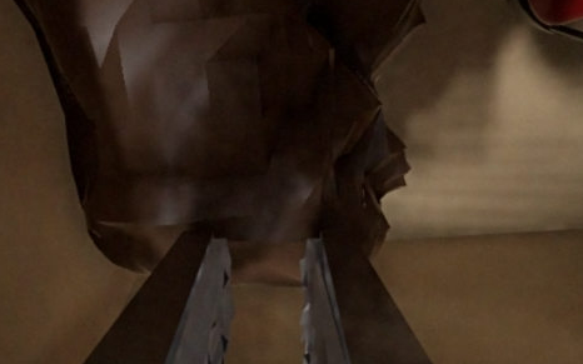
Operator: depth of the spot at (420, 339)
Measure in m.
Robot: 0.080 m.
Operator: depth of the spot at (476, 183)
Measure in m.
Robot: 0.105 m.
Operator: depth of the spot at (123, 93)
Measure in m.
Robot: 0.064 m.
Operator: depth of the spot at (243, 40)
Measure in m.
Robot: 0.063 m.
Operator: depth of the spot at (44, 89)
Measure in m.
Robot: 0.071 m.
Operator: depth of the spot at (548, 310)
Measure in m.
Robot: 0.085 m.
